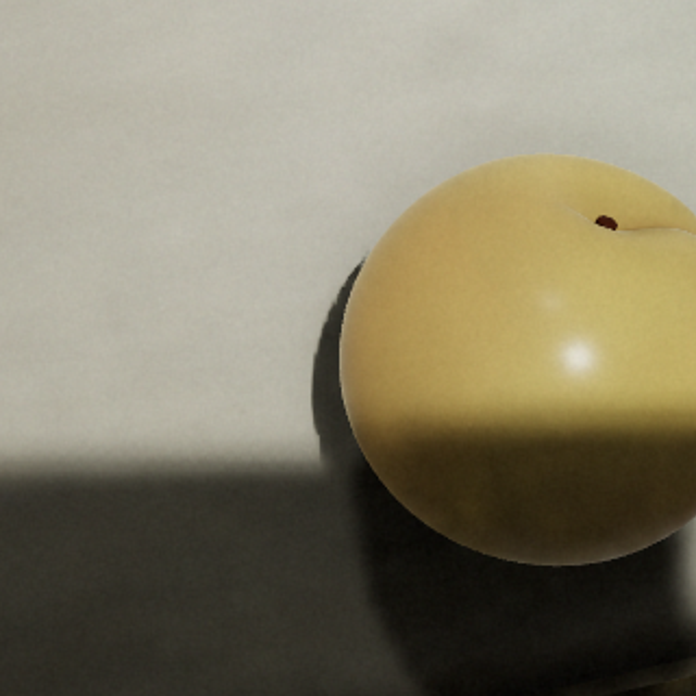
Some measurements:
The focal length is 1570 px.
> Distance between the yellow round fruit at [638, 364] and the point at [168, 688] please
It comes to 4.2 inches.
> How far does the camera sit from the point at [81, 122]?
About 9.8 inches from the camera.
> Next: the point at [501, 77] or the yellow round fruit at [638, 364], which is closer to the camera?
Should be the yellow round fruit at [638, 364].
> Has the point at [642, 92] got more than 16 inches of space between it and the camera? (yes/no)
no
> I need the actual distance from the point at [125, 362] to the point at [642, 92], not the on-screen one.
They're about 3.7 inches apart.
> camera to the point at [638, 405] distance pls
Somewhere near 7.8 inches.
